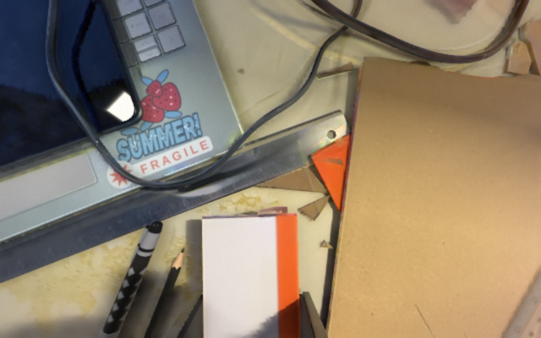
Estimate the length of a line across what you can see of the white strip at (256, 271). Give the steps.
True size ≈ 5.8 cm
Edges: (202, 273), (298, 271)
Apparent size = sqrt((298 - 202)^2 + (273 - 271)^2) = 96 px
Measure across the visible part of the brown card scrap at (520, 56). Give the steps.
True size ≈ 1.8 cm
Edges: (507, 55), (530, 58)
Apparent size = sqrt((530 - 507)^2 + (58 - 55)^2) = 23 px
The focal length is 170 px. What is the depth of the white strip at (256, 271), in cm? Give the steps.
Depth = focal length * true size / apparent size = 170 * 5.8 / 96 = 10.3 cm
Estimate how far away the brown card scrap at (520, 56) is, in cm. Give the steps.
Depth = focal length * true size / apparent size = 170 * 1.8 / 23 = 13.3 cm
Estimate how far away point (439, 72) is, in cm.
12.7
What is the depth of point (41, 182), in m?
0.126
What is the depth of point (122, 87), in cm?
11.8
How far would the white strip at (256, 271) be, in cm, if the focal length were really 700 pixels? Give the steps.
Depth = focal length * true size / apparent size = 700 * 5.8 / 96 = 42.3 cm
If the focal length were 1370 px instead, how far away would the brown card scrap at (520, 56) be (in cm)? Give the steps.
Depth = focal length * true size / apparent size = 1370 * 1.8 / 23 = 107.2 cm
